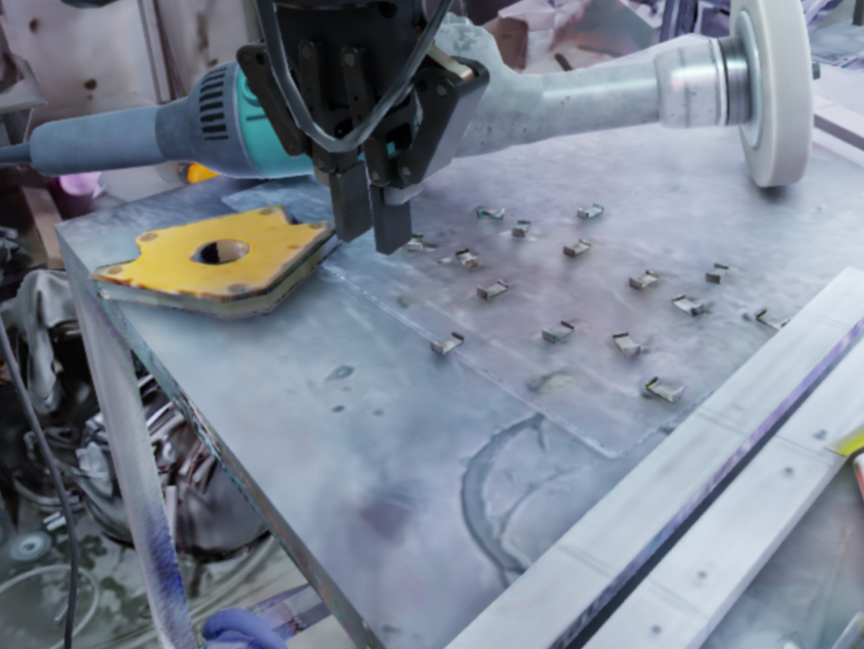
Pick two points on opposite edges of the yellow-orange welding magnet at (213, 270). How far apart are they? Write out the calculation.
Physical size ≈ 14.1 cm
Edge pixels: (97, 293), (341, 245)
Apparent size = sqrt((341 - 97)^2 + (293 - 245)^2) = 249 px
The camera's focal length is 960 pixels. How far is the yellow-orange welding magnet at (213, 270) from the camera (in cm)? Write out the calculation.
Depth = focal length * physical size / apparent size = 960 * 14.1 / 249 = 54.4 cm
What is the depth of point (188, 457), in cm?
135.5
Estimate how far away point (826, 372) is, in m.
0.45
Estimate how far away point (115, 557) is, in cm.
150.0
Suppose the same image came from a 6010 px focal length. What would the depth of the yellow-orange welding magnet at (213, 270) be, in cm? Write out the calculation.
Depth = focal length * physical size / apparent size = 6010 * 14.1 / 249 = 340.3 cm
